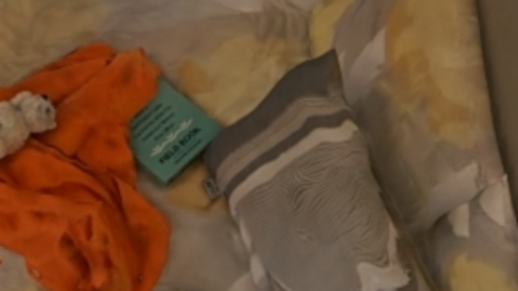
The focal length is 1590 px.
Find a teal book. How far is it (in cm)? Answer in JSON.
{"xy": [169, 124], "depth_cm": 308.6}
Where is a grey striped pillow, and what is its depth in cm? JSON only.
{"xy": [333, 244], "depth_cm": 278.9}
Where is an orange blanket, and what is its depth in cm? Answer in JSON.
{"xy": [60, 193], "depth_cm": 294.2}
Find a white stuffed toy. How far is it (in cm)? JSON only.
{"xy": [2, 137], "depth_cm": 294.3}
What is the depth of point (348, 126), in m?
2.893
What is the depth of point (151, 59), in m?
3.168
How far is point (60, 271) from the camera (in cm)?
291.3
